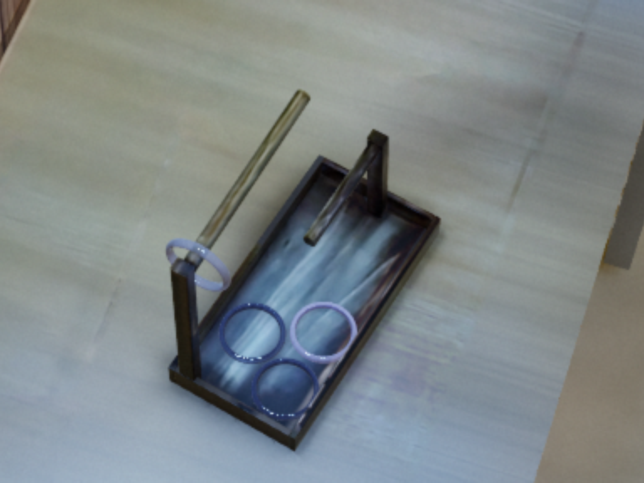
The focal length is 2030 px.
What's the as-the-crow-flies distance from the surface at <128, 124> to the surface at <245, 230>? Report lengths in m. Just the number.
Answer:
0.19
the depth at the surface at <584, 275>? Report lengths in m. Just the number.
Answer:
2.15
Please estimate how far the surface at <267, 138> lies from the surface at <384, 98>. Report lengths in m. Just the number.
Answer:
0.35
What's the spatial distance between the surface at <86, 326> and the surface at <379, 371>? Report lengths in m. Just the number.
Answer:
0.31
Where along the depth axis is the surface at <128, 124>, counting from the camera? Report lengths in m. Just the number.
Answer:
2.23
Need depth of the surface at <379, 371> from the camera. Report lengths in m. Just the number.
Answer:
2.09
